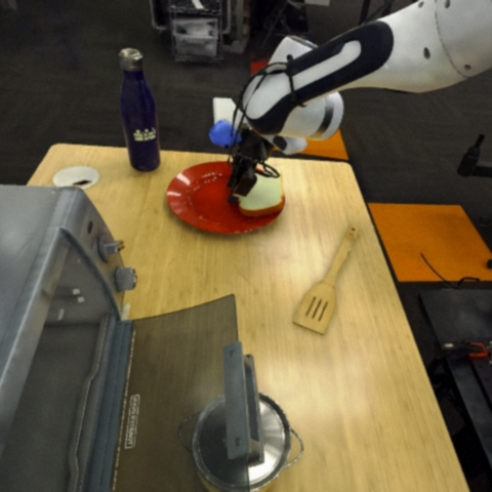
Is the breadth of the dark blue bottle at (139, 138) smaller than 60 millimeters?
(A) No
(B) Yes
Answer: A
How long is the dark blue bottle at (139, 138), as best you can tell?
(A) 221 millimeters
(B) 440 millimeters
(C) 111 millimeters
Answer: A
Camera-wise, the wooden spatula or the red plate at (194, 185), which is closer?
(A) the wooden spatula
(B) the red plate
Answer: A
